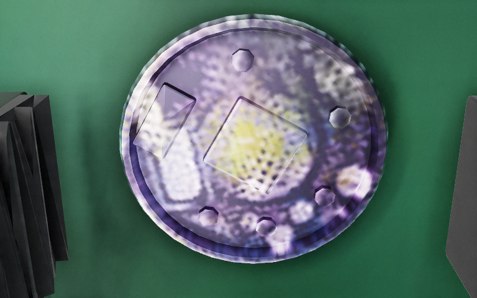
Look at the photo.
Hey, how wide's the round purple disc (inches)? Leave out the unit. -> 1.7
